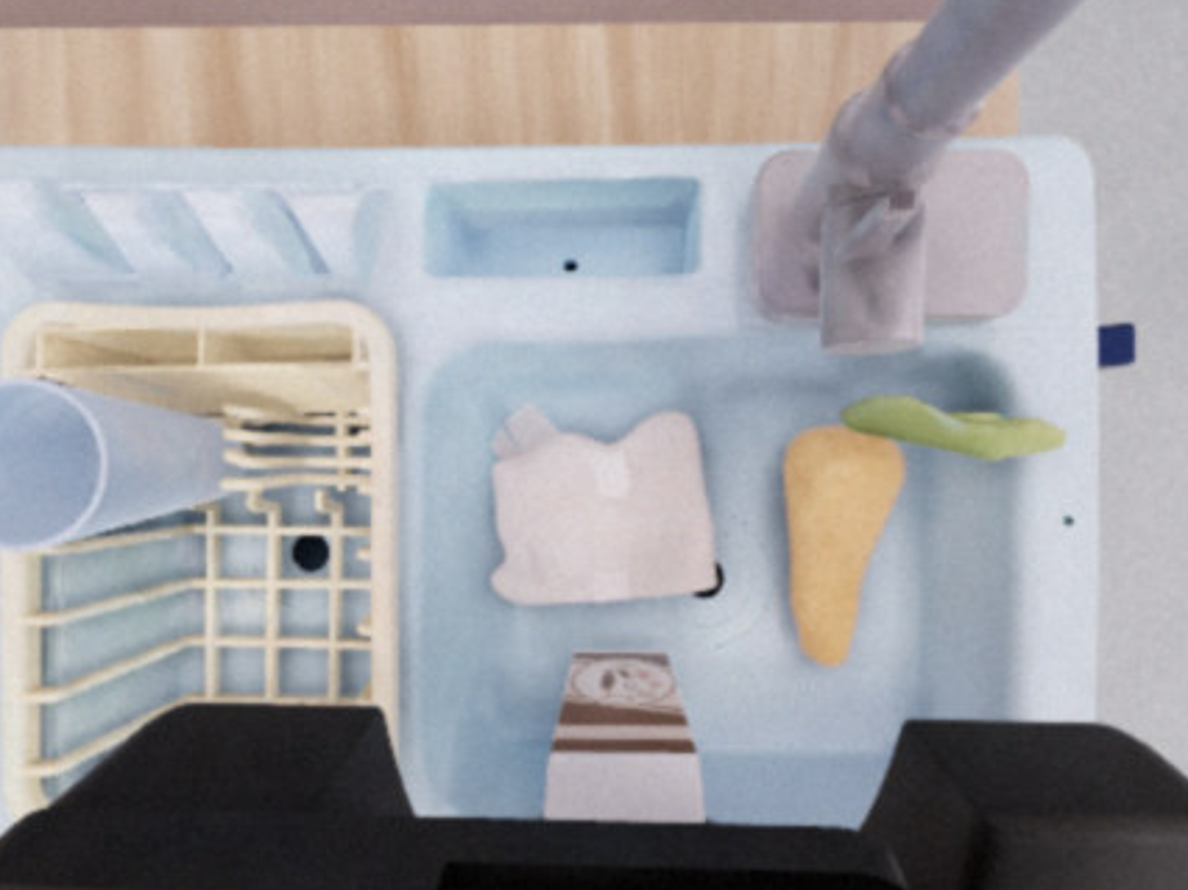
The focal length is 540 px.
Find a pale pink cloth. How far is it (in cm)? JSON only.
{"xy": [553, 492], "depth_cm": 22.6}
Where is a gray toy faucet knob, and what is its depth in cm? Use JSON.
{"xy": [860, 285], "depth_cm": 13.2}
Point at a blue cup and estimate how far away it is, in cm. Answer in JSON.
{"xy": [12, 456], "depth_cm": 16.6}
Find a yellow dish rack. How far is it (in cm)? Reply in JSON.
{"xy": [48, 338], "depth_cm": 18.3}
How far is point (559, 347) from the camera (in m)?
0.193
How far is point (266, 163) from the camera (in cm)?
18.6
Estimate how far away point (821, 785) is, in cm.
21.5
